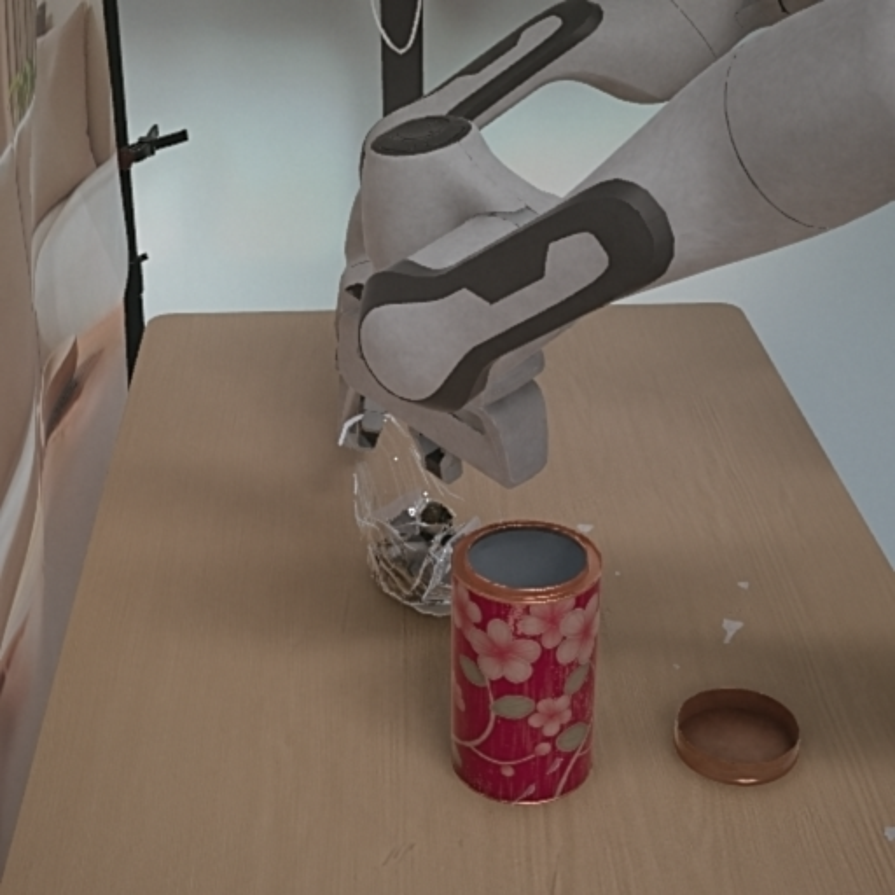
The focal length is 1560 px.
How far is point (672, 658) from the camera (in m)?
1.241
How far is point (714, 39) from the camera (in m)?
1.385
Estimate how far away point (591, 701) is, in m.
1.084
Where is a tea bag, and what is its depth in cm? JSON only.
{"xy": [422, 535], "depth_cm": 130.2}
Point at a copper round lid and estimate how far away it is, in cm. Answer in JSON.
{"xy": [759, 742], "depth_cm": 114.6}
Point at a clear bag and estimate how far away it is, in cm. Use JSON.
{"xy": [387, 476], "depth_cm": 137.5}
